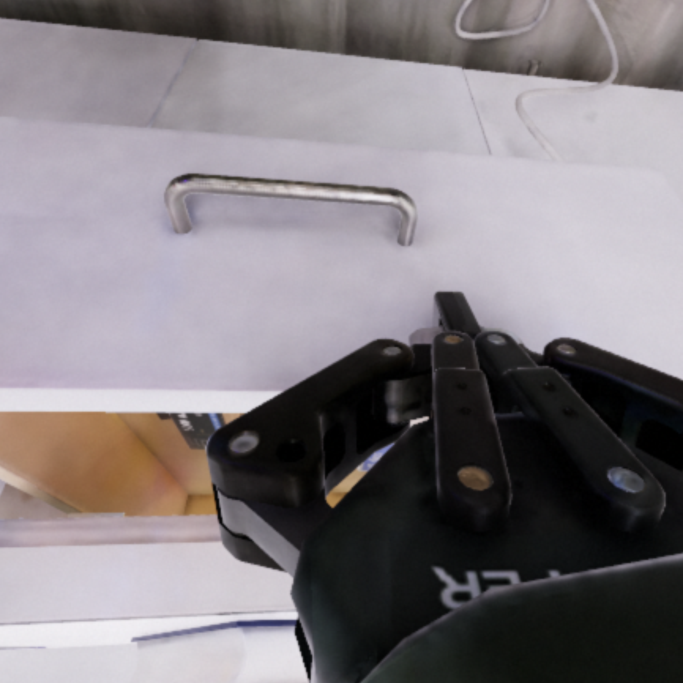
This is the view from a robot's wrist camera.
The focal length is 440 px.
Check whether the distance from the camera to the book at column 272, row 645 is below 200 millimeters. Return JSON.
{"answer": false}

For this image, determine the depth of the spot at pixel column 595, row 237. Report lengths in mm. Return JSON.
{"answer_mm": 207}

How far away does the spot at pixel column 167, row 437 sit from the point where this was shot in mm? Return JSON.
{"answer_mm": 488}

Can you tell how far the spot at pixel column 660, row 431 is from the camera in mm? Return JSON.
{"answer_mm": 109}

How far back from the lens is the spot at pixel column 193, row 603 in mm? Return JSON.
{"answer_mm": 290}

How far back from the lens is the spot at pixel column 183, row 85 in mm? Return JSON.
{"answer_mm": 607}

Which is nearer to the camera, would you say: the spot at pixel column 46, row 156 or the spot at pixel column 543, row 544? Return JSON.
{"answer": "spot at pixel column 543, row 544"}

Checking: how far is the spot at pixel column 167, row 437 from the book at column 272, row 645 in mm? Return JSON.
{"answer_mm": 231}

